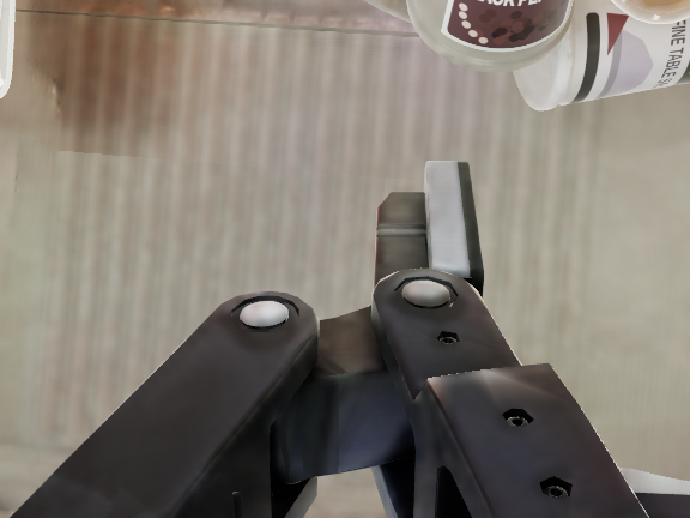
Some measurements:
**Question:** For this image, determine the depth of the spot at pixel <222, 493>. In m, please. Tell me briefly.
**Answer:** Looks like 0.101 m.

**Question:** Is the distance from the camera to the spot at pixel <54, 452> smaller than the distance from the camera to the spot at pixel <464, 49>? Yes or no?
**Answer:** No.

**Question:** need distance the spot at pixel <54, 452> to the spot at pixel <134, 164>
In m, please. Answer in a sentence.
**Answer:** I'd say 0.121 m.

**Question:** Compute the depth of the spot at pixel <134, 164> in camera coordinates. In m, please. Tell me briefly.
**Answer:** Somewhere near 0.433 m.

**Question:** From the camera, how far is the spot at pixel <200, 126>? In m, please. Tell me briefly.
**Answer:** Close to 0.429 m.

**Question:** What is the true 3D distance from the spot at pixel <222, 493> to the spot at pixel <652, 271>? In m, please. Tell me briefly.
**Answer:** About 0.329 m, straight-line.

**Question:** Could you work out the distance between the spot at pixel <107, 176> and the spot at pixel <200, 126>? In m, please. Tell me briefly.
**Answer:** Somewhere around 0.043 m.

